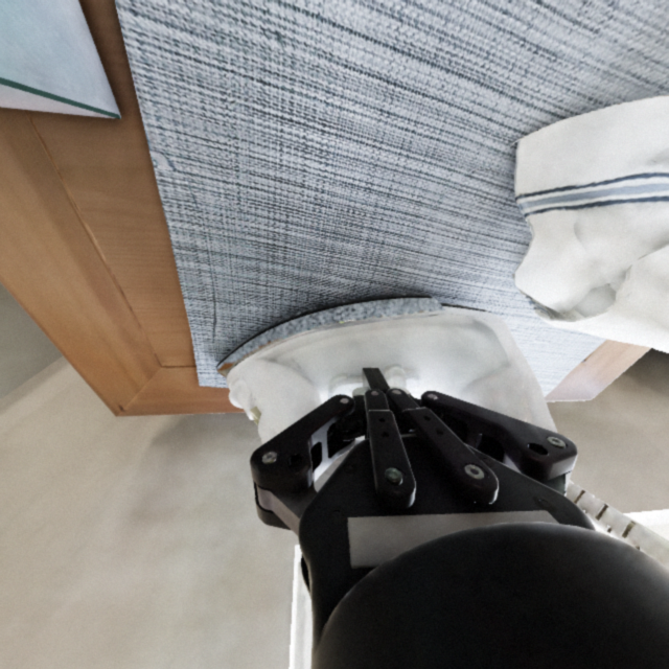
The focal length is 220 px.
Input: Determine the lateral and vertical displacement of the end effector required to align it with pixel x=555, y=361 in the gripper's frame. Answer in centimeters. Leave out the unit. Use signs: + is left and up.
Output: -24.3, -2.0
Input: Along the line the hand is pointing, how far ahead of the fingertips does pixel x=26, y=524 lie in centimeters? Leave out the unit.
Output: 3.1
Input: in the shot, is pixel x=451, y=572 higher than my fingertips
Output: No
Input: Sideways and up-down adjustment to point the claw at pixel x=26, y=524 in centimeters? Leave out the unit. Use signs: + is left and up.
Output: 36.0, -18.0
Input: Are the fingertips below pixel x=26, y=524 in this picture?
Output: No
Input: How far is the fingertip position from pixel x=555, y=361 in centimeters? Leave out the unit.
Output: 25.7
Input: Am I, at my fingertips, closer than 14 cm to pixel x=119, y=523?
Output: No
